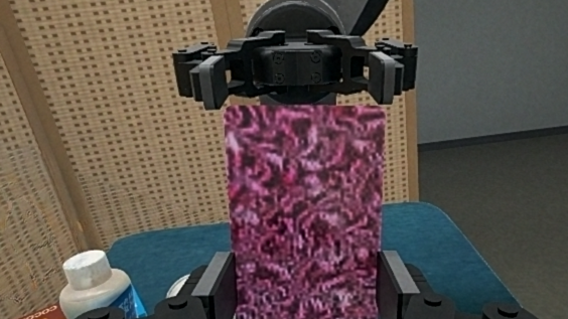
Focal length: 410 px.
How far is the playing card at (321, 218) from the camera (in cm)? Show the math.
Physical size ≈ 5.6 cm
Edge pixels: (229, 218), (381, 218)
Size in pixels = 381 - 229 = 152 px
Distance = focal length · physical size / size in pixels = 410 · 5.6 / 152 = 15.1 cm
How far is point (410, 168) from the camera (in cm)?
127.4
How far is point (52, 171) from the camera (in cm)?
103.7
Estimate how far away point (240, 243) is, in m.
0.15
